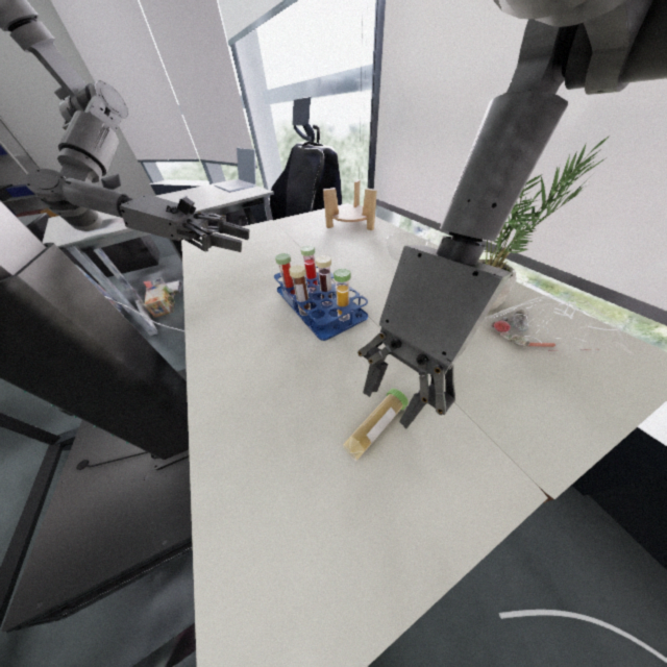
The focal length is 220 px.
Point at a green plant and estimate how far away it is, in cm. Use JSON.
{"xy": [516, 244], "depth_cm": 40.8}
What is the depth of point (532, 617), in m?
0.68
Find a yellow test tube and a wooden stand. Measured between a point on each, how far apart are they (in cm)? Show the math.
Yellow test tube: at (368, 434), depth: about 30.9 cm
Wooden stand: at (352, 211), depth: about 91.6 cm
Gap in the image plane: about 64.4 cm
Depth gap = 91.6 - 30.9 = 60.7 cm
Straight-line distance = sqrt(gap in the image plane^2 + depth gap^2) = sqrt(64.4^2 + 60.7^2) = 88.5 cm
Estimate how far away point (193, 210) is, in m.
0.45
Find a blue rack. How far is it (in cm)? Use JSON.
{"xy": [318, 315], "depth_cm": 53.2}
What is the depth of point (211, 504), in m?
0.28
